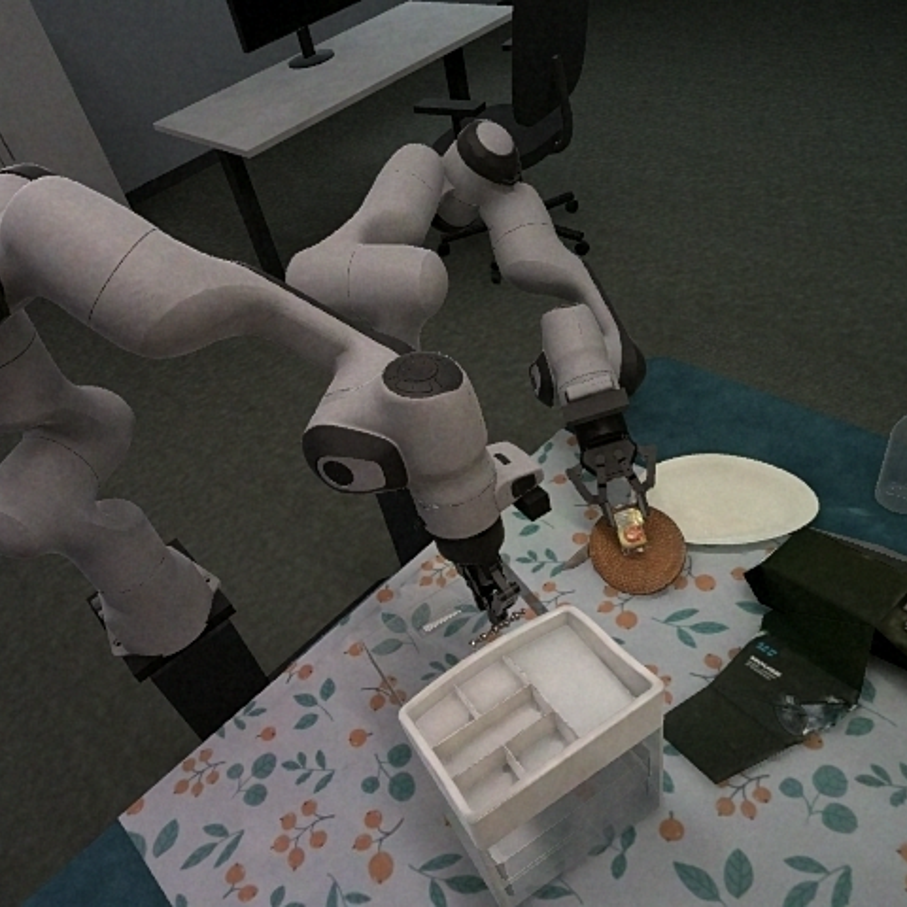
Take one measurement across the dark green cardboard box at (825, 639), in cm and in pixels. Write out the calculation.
Real size ≈ 21.5 cm
Edge pixels: (792, 535), (849, 712)
Size in the image = √((849 − 792)² + (712 − 535)²) = 186 px
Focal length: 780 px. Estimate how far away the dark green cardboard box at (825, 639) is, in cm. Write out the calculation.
Depth = focal length × real size / size in the image = 780 × 21.5 / 186 = 90.2 cm
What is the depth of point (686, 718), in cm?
94.5
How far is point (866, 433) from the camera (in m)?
1.22
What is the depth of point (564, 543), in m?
1.19
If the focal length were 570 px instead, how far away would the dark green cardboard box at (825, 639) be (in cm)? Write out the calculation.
Depth = focal length × real size / size in the image = 570 × 21.5 / 186 = 65.9 cm
